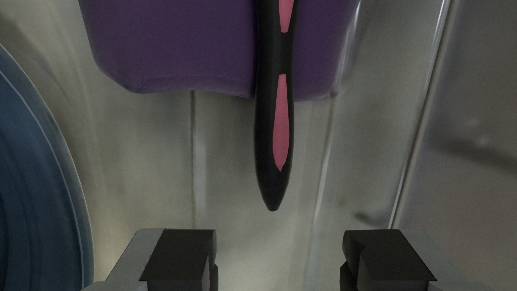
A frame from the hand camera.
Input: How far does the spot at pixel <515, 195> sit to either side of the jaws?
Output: 9.0 centimeters right
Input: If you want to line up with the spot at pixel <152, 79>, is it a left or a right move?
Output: left
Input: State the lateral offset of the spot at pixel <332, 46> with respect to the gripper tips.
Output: 2.1 centimeters right
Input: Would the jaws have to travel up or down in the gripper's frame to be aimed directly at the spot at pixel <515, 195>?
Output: down
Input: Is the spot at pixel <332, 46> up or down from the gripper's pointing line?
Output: up
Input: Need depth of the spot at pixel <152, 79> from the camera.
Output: about 8.5 centimeters
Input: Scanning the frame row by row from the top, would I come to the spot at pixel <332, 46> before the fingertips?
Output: yes
